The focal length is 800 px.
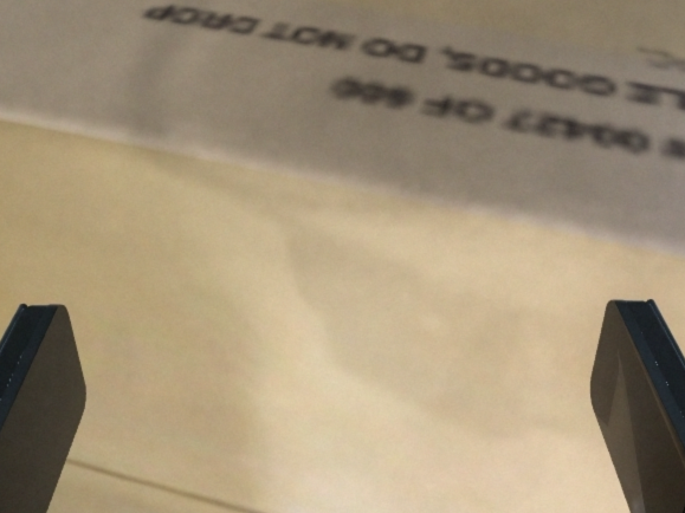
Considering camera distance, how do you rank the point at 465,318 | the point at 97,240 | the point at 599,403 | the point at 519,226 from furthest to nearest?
1. the point at 97,240
2. the point at 465,318
3. the point at 519,226
4. the point at 599,403

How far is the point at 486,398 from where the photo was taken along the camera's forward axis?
0.20 metres

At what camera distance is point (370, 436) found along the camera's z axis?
23.5 cm

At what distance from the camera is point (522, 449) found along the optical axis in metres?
0.22

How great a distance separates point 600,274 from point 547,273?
11 millimetres

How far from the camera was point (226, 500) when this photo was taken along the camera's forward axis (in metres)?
0.30

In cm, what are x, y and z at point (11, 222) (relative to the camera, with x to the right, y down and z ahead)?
(-8.8, -0.9, 21.2)

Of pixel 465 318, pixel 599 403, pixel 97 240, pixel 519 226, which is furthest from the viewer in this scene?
pixel 97 240

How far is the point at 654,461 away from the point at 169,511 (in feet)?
0.83

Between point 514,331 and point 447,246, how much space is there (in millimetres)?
28

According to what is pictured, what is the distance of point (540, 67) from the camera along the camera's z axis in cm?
20.0

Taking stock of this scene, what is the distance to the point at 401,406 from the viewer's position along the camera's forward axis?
0.717 ft

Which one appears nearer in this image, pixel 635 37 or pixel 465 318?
pixel 465 318

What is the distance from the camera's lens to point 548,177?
0.17m

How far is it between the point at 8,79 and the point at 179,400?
4.32 inches

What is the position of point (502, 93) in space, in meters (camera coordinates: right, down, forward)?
(0.038, -0.039, 0.192)

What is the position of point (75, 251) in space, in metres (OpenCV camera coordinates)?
(-0.071, -0.001, 0.213)

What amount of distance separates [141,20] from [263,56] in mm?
38

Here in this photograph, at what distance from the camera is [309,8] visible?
0.720 feet

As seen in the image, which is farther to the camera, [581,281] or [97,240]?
[97,240]

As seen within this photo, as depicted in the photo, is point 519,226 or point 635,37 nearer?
point 519,226

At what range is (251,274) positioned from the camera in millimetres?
198

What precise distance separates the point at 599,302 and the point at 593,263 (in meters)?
0.01
